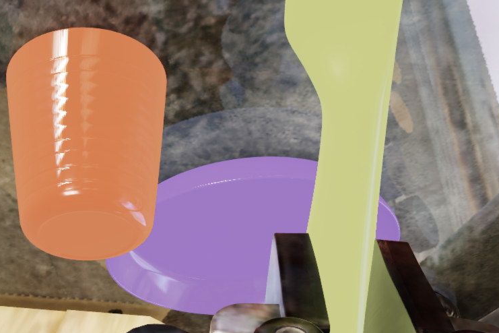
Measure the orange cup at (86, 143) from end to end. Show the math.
Actual size ≈ 10.3 cm
Edges: (86, 27), (86, 260)
Size in the image = 260 − 27 = 233 px
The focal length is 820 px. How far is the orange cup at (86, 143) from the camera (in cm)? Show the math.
Depth = focal length × actual size / size in the image = 820 × 10.3 / 233 = 36.2 cm
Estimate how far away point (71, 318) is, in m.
0.608
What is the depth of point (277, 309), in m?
0.142
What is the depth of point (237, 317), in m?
0.138
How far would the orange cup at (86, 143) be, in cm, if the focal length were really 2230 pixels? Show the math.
Depth = focal length × actual size / size in the image = 2230 × 10.3 / 233 = 98.6 cm
